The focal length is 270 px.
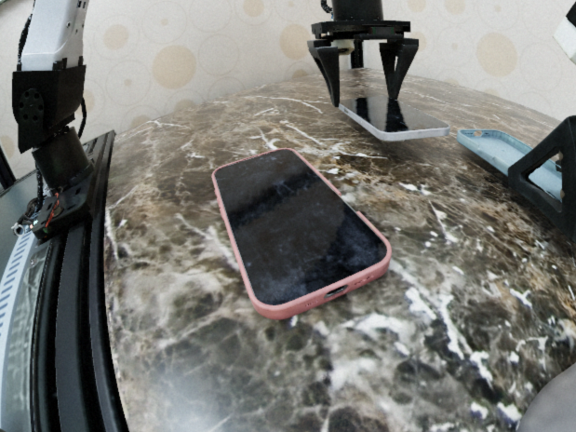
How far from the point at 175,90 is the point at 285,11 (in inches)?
14.12

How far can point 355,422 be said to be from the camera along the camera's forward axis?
0.07 m

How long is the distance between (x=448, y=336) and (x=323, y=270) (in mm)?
66

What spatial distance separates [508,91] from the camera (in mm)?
417

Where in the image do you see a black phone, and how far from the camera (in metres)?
(392,124), 0.207 metres

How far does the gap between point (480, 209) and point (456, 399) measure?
13.1cm

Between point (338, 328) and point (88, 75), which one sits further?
point (88, 75)

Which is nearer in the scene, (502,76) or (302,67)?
(502,76)

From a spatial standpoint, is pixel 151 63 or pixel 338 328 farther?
pixel 151 63

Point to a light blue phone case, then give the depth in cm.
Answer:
(494, 142), 21.0 cm

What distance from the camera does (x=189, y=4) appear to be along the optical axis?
44.5 cm

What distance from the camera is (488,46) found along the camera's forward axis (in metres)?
0.40

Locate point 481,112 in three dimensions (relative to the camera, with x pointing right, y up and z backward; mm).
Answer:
(306, 163, -326)

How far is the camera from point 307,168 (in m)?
0.20

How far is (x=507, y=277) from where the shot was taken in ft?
0.36

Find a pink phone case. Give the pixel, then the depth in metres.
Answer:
[295,310], 0.113 metres

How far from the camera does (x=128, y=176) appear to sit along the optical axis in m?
0.27

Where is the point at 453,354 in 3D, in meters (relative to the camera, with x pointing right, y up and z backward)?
(0.069, -0.058, -0.087)

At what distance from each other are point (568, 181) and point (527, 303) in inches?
2.73

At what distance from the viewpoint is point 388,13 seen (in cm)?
57.2
